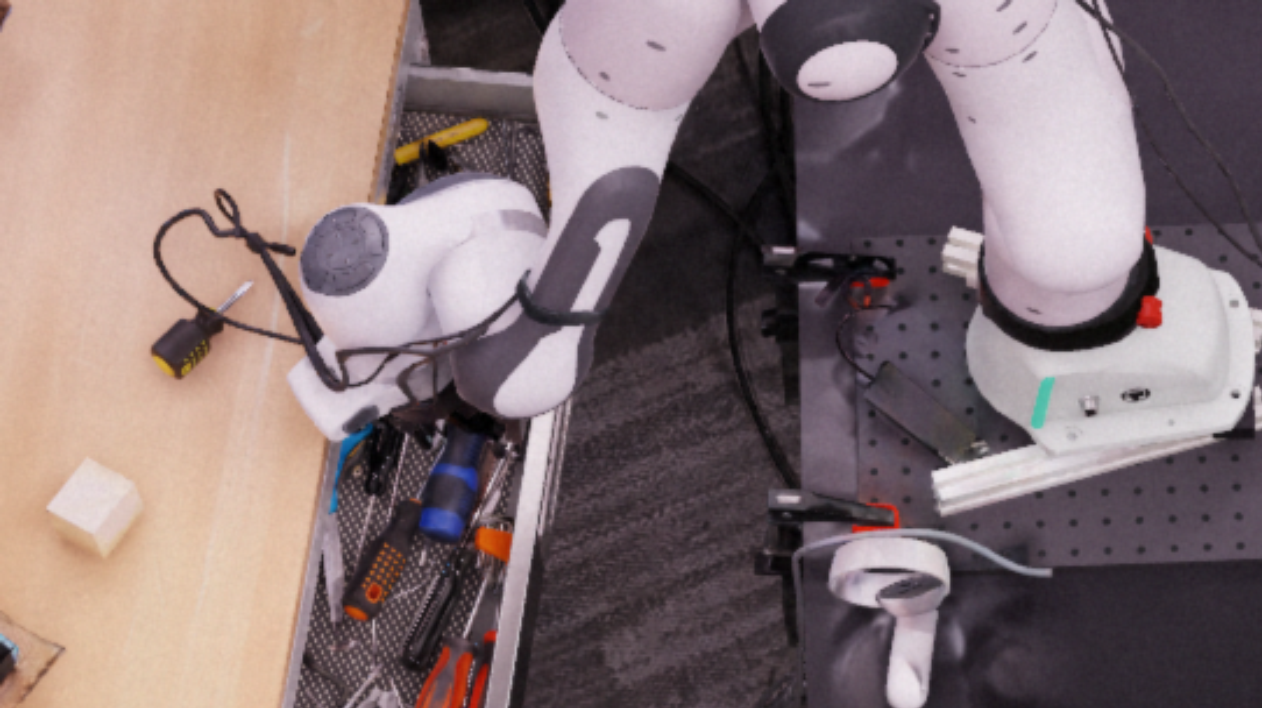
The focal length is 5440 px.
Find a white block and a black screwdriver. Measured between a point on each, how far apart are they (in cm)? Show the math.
White block: pixel (101, 522), depth ≈ 403.8 cm
Black screwdriver: pixel (452, 590), depth ≈ 416.8 cm
Gap in the image plane ≈ 25.5 cm
Depth gap = 416.8 − 403.8 = 13.0 cm
Straight-line distance = √(gap in the image plane² + depth gap²) = √(25.5² + 13.0²) = 28.6 cm
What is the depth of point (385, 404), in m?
3.99
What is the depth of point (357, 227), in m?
3.86
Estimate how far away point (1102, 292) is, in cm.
406.9
